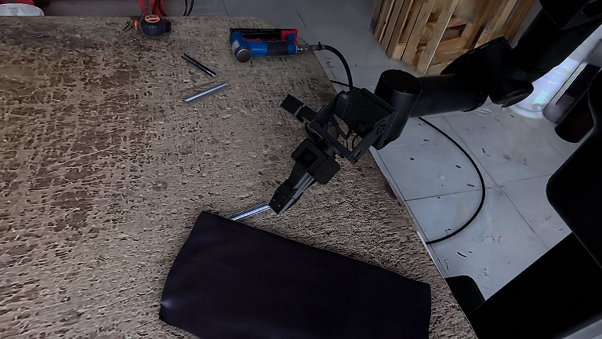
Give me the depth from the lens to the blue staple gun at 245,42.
40.8 inches
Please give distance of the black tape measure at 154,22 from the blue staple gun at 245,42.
10.1 inches
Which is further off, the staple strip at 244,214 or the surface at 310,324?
The staple strip at 244,214
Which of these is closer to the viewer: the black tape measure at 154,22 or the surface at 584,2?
The surface at 584,2
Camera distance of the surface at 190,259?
24.1 inches
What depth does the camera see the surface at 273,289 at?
23.5 inches
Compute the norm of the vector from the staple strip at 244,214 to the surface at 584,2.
23.5 inches
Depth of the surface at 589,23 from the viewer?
21.2 inches
